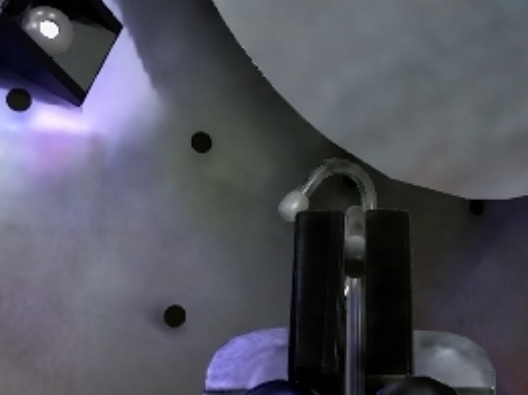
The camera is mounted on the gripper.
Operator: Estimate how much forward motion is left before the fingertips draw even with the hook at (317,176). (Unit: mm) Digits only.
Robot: 54
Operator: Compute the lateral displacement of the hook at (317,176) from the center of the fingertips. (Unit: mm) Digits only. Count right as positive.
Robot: -10
